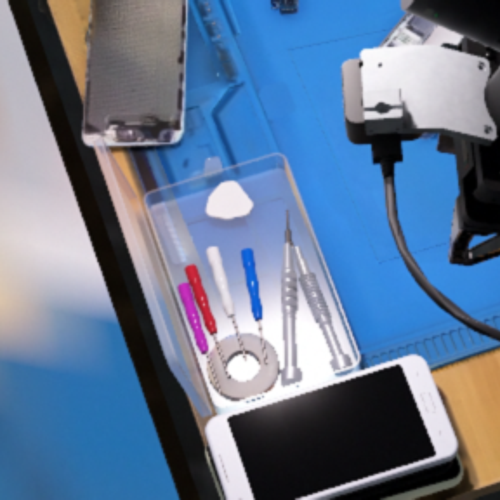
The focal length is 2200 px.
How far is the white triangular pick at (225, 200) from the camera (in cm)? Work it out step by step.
True span ≈ 3.0 cm
Edges: (208, 200), (251, 200)
Span in pixels = 251 - 208 = 43 px
Distance = focal length * true span / span in pixels = 2200 * 3.0 / 43 = 153.5 cm
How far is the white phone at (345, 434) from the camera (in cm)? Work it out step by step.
True span ≈ 15.0 cm
Edges: (218, 474), (442, 404)
Span in pixels = sqrt((442 - 218)^2 + (474 - 404)^2) = 235 px
Distance = focal length * true span / span in pixels = 2200 * 15.0 / 235 = 140.4 cm
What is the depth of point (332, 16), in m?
1.600
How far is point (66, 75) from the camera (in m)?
2.105
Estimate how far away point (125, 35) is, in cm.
159.8
